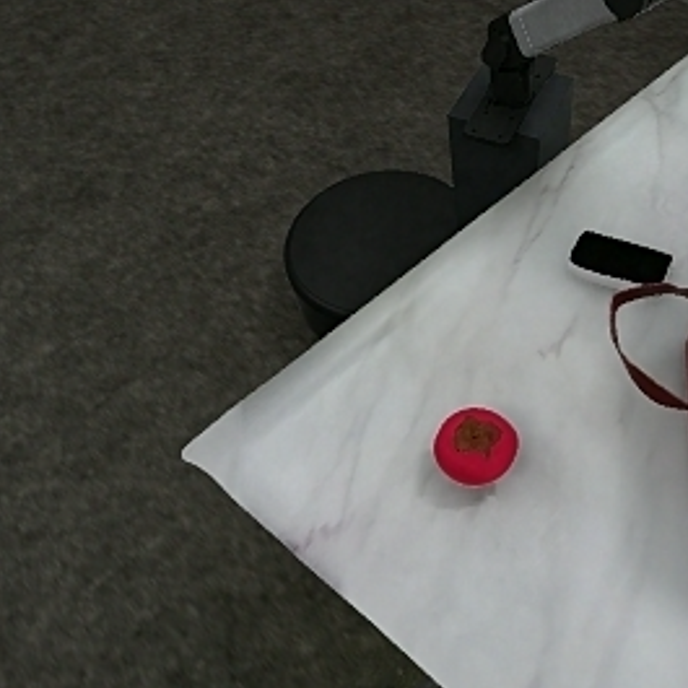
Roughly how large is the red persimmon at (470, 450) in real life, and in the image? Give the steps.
Real span ≈ 7.9 cm
Endpoints: (446, 475), (503, 418)
Apparent span = √((503 − 446)² + (475 − 418)²) = 81 px
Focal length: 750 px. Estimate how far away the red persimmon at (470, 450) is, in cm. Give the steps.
Distance = focal length × real span ÷ apparent span = 750 × 7.9 ÷ 81 = 73.1 cm
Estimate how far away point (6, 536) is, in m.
1.563
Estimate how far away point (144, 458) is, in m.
1.640
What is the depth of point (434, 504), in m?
0.756
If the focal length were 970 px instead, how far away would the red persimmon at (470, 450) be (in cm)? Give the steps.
Distance = focal length × real span ÷ apparent span = 970 × 7.9 ÷ 81 = 94.6 cm
